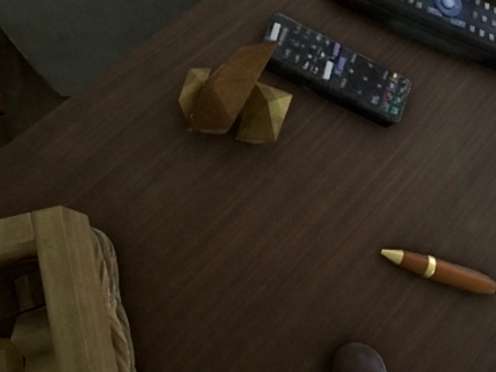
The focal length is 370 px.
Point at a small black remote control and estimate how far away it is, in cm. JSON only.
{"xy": [359, 93], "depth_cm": 30.3}
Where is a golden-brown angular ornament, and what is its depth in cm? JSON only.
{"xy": [209, 101], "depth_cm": 23.6}
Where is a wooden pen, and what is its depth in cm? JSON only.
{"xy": [449, 269], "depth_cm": 29.3}
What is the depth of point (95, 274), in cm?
17.8
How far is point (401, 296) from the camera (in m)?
0.29
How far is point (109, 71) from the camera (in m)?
0.29
